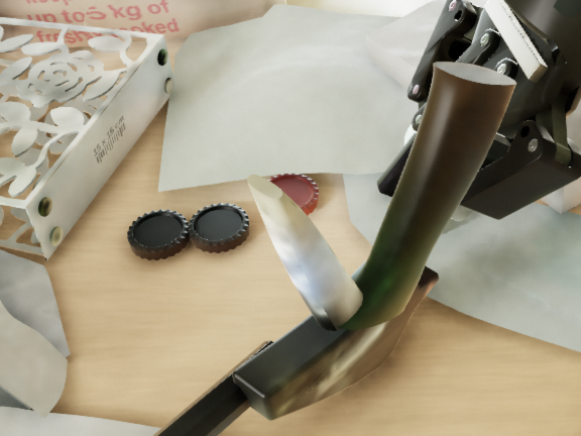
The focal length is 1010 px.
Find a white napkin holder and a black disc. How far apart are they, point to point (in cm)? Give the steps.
White napkin holder: at (102, 140), depth: about 55.0 cm
Black disc: at (172, 231), depth: about 52.5 cm
Difference in the image plane: about 6.6 cm
Depth difference = 55.0 - 52.5 = 2.5 cm
Total distance = sqrt(difference in the image plane^2 + depth difference^2) = sqrt(6.6^2 + 2.5^2) = 7.1 cm
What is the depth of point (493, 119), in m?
0.400
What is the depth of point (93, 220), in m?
0.544
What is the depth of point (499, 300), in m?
0.481
